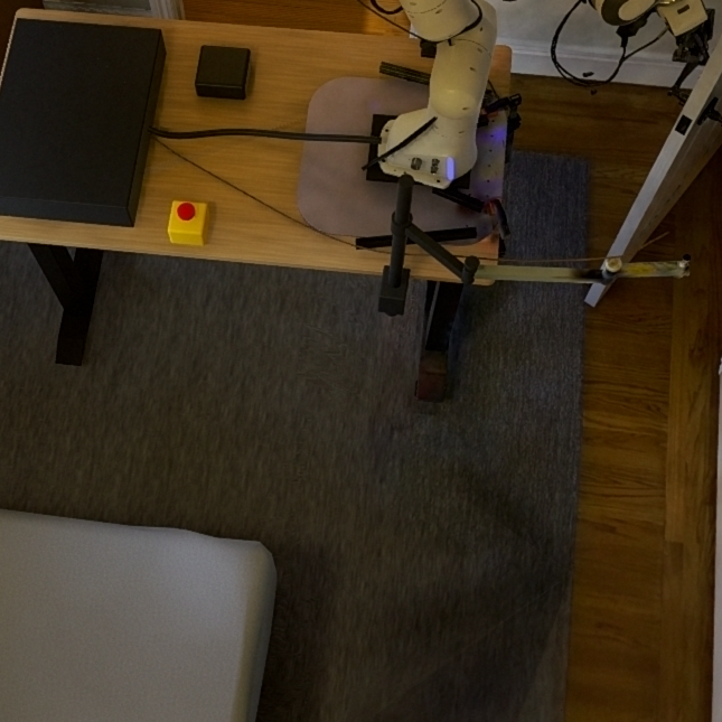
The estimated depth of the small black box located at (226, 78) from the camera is 2.5 meters.
